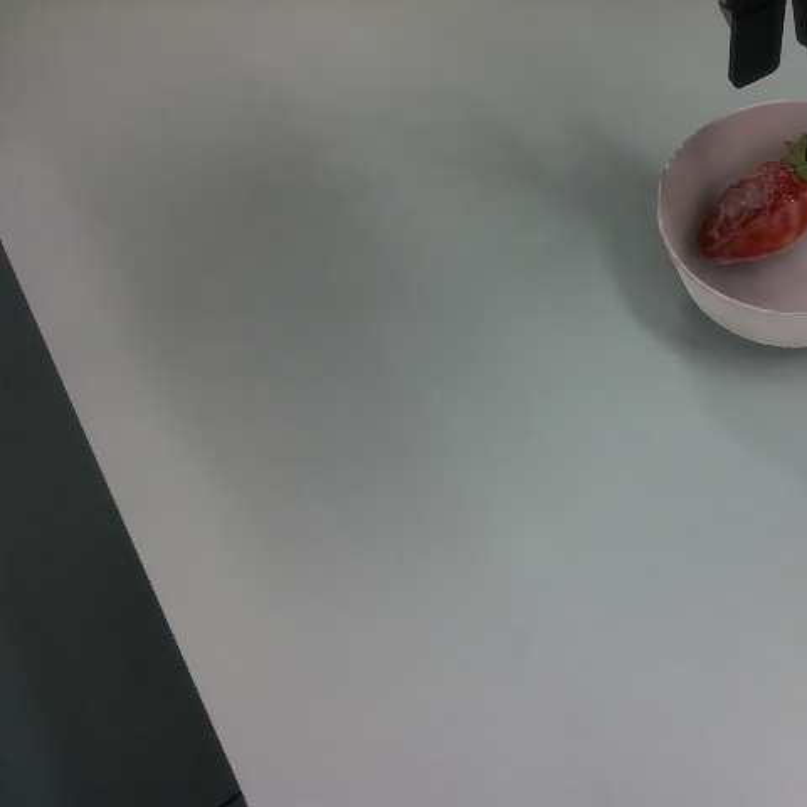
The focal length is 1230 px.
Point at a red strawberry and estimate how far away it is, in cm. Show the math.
Location: (747, 221)
Edges: (744, 171), (798, 240)
Size in pixels = √((798 − 744)² + (240 − 171)²) = 88 px
Actual size ≈ 4.0 cm
Depth = focal length × actual size ÷ size in pixels = 1230 × 4.0 ÷ 88 = 55.9 cm
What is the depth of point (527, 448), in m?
0.53
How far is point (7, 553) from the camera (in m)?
1.41
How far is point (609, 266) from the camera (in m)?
0.57
